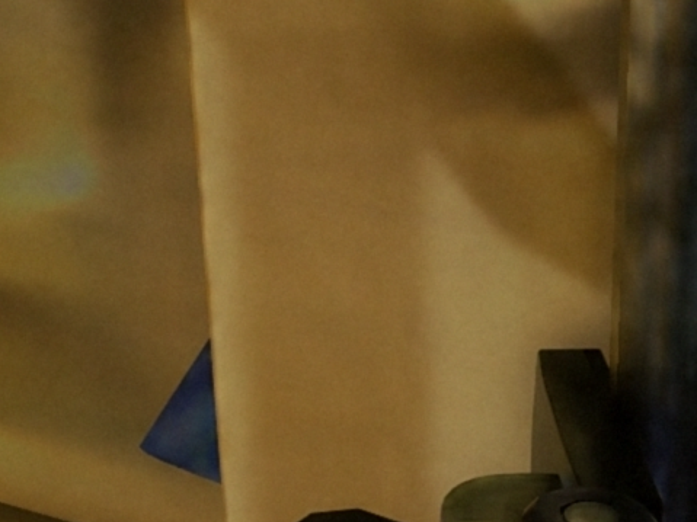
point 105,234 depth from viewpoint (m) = 0.395
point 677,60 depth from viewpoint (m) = 0.135
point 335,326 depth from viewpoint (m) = 0.203
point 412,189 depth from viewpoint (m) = 0.189
